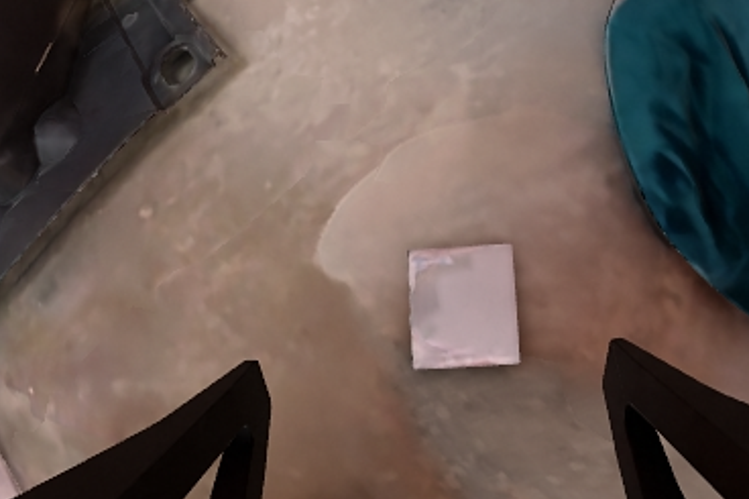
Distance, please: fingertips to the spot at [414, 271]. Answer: 14.5 cm, roughly.
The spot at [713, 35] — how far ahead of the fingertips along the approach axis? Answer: Approx. 17.5 cm.
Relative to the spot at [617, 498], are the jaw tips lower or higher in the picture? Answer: The jaw tips are higher in the picture.
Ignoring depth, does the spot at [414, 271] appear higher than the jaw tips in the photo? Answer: Yes.
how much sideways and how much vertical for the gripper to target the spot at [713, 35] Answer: Roughly 15.2 cm to the right and 5.9 cm up.
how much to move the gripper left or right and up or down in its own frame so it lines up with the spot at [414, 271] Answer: Aligning the claw with the spot at [414, 271] in the tool frame takes 0.5 cm to the left and 5.7 cm down.
